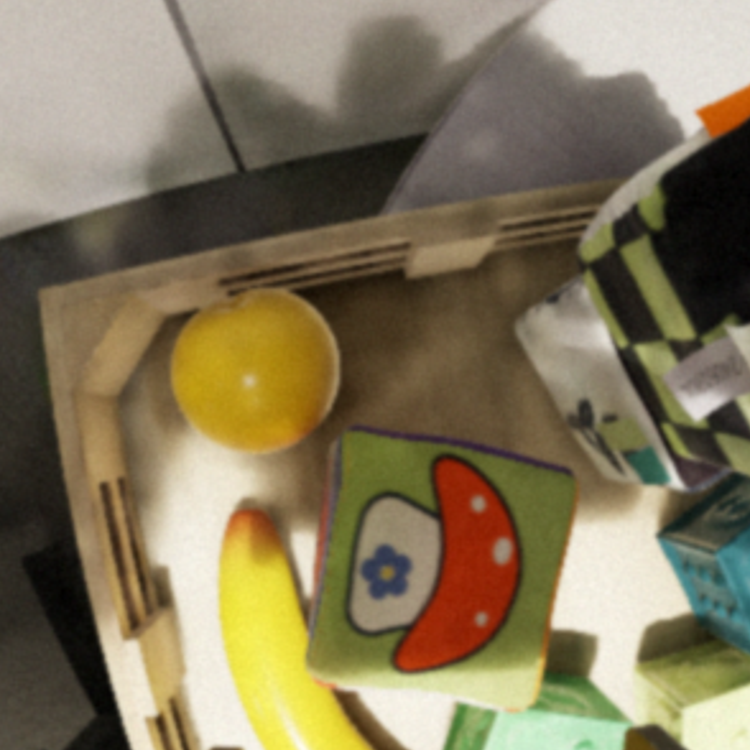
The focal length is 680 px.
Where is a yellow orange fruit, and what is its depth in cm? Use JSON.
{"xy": [220, 366], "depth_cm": 21.9}
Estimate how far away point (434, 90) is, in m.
0.905
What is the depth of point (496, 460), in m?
0.196
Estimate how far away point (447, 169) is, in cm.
29.0
